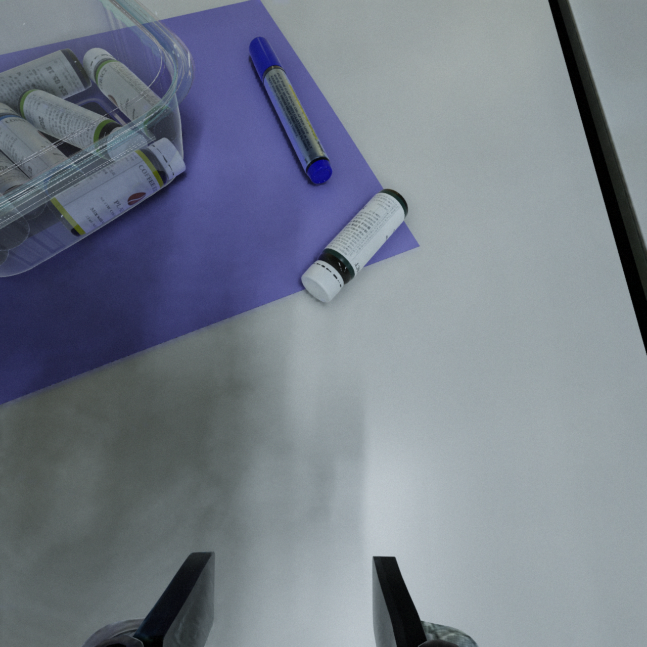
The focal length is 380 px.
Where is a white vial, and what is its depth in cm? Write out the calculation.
Location: (382, 212)
Edges: (350, 220), (380, 247)
Apparent span = √((380 - 350)² + (247 - 220)²) = 40 px
True span ≈ 2.3 cm
Distance from the camera = focal length × true span / apparent span = 380 × 2.3 / 40 = 21.8 cm
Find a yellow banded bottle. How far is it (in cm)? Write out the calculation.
Location: (91, 222)
Edges: (73, 235), (166, 173)
Apparent span = √((166 - 73)² + (235 - 173)²) = 112 px
True span ≈ 6.3 cm
Distance from the camera = focal length × true span / apparent span = 380 × 6.3 / 112 = 21.4 cm
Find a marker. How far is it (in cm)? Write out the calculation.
Location: (319, 164)
Edges: (285, 130), (308, 118)
Apparent span = √((308 - 285)² + (130 - 118)²) = 26 px
True span ≈ 1.7 cm
Distance from the camera = focal length × true span / apparent span = 380 × 1.7 / 26 = 24.8 cm
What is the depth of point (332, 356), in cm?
21.3
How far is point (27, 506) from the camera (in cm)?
17.8
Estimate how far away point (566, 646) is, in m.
0.172
